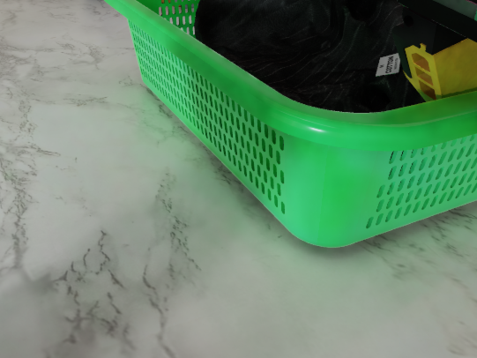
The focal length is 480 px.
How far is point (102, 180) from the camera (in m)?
0.35
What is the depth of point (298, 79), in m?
0.39
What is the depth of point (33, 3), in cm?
82.4
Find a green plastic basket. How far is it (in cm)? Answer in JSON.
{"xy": [346, 177], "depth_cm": 24.8}
